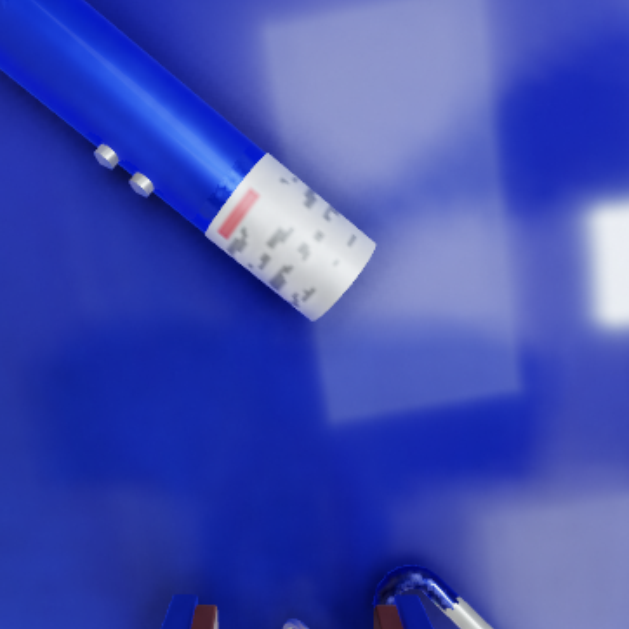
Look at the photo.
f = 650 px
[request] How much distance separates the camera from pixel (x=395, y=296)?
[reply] ~10 cm
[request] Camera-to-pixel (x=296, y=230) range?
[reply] ~8 cm
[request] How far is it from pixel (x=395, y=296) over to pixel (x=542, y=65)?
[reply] ~4 cm
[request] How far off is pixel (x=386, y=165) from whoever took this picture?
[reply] ~9 cm
